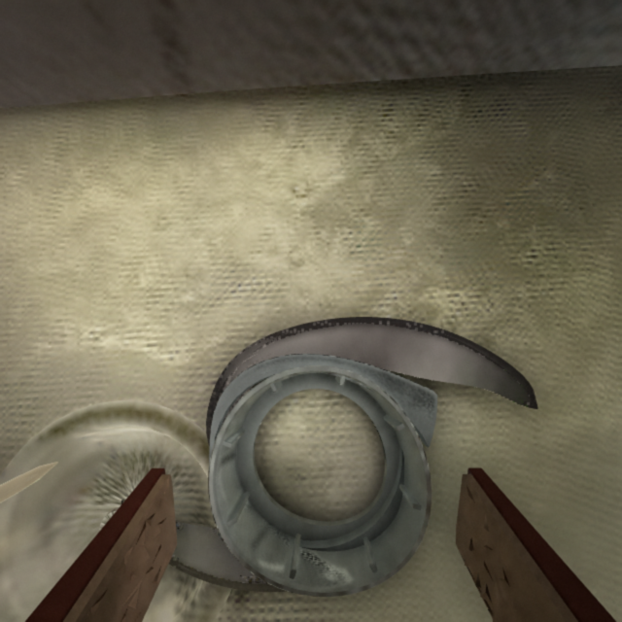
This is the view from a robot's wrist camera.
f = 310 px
<question>Distance of the long thin beige strip at (15, 488) from the lens? No need to be exact. Tell me briefly.</question>
<answer>I'd say 10cm.</answer>
<question>Report the depth value at point (233, 535). No need to be exact. Tell me briefly.</question>
<answer>About 9cm from the camera.</answer>
<question>Give the depth of the grey food processor blade at (278, 549) relative to the camera. No need to be exact. Tell me briefly.</question>
<answer>Maybe 9cm.</answer>
<question>Tell me the distance from the camera to point (277, 23). No need to be exact. Tell me briefly.</question>
<answer>Roughly 11cm from the viewpoint.</answer>
<question>Could you figure out which of point (328, 138) and point (412, 418) is farther away? Tell me briefly.</question>
<answer>Point (328, 138).</answer>
<question>Next, the distance between the long thin beige strip at (15, 488) and the grey food processor blade at (278, 549). No need to be exact. Tell me briefly.</question>
<answer>Roughly 8cm in a straight line.</answer>
